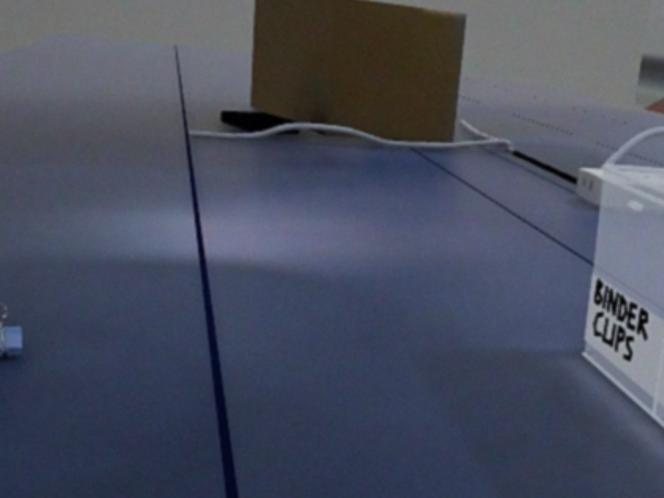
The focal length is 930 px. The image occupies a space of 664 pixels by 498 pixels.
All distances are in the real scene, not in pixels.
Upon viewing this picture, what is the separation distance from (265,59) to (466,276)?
68.6 centimetres

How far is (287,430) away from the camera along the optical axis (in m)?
0.263

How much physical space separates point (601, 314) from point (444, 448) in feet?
0.318

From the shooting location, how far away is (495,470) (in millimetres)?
244

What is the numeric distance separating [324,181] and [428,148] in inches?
10.65

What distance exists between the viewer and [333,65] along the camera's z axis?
0.914 metres

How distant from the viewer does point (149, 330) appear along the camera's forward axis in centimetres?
33.9

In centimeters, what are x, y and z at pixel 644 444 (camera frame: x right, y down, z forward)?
(9.3, 5.9, 26.4)

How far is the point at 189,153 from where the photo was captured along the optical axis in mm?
745

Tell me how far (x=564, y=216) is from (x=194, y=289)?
31.8cm

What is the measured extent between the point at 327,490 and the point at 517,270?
258 mm

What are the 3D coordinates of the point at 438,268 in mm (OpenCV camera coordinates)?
(53, 10, 455)

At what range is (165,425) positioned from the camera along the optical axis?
10.35 inches

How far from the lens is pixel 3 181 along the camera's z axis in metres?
0.576

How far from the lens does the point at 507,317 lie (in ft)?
1.254

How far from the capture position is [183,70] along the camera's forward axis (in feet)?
5.243

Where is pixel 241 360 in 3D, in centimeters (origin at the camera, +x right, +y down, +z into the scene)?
(-2.9, 3.7, 31.5)
